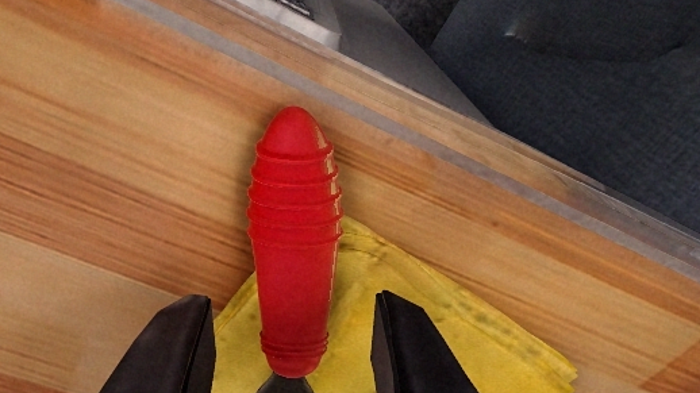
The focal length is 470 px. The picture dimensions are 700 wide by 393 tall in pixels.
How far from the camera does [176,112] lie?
110mm

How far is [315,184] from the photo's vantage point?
107 millimetres

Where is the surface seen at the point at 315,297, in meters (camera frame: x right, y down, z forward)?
(-0.010, 0.026, 0.125)

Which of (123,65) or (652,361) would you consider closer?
(123,65)

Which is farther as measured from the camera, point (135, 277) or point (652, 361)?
point (652, 361)

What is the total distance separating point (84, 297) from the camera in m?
0.137

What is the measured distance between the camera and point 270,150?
0.105 meters

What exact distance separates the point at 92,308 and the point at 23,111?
0.211 feet

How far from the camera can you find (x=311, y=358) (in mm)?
143

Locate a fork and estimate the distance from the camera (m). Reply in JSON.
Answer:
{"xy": [292, 326], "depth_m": 0.130}

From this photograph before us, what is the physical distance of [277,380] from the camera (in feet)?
0.494

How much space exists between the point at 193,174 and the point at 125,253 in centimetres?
3.4

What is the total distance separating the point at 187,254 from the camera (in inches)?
5.19

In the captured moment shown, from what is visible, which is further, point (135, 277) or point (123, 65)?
point (135, 277)

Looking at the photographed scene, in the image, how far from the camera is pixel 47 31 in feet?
0.318

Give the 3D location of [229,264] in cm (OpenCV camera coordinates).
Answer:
(-3.6, 1.9, 13.5)

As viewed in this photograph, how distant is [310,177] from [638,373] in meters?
0.138

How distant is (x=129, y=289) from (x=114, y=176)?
39mm
